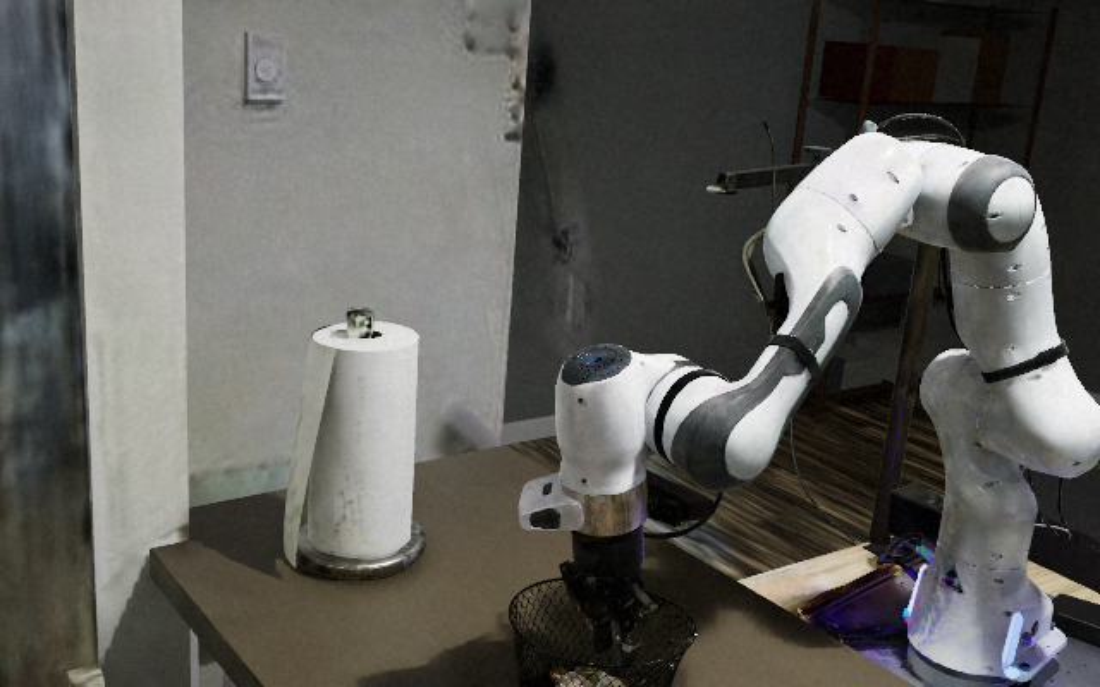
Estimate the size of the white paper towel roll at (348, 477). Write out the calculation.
Physical span ≈ 28.6 cm
Opposite edges: (345, 556), (356, 338)
Span in the image = √((356 - 345)² + (556 - 338)²) = 218 px
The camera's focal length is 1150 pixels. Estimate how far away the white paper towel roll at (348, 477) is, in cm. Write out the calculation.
Distance = focal length × physical span / span in the image = 1150 × 28.6 / 218 = 150.9 cm
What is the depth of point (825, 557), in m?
1.871
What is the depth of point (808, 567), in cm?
183.1
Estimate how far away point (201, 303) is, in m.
2.195
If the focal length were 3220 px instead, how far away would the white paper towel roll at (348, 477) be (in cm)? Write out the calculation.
Distance = focal length × physical span / span in the image = 3220 × 28.6 / 218 = 422.4 cm
